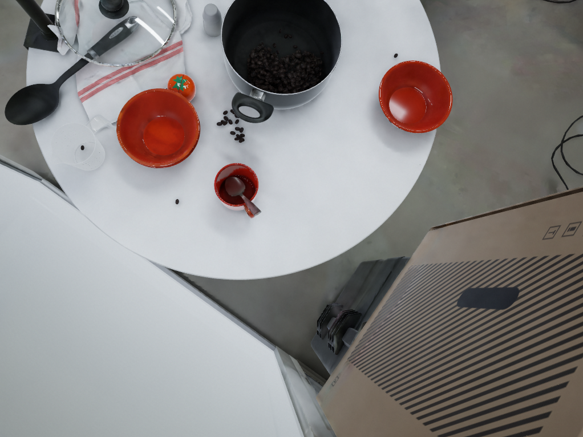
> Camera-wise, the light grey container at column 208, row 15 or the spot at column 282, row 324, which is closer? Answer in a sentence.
In the depth comparison of the light grey container at column 208, row 15 and the spot at column 282, row 324, the closer one is the light grey container at column 208, row 15.
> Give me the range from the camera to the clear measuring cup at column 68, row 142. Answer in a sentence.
From the lens, the clear measuring cup at column 68, row 142 is about 90.6 centimeters away.
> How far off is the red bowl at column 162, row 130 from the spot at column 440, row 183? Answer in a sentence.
The estimated distance from the red bowl at column 162, row 130 to the spot at column 440, row 183 is 120.2 centimeters.
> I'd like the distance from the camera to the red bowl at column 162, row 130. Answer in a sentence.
The estimated depth of the red bowl at column 162, row 130 from the camera is 94.1 centimeters.
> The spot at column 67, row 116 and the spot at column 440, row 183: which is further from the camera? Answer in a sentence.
Seen from the camera, of the spot at column 67, row 116 and the spot at column 440, row 183 the further one is the spot at column 440, row 183.
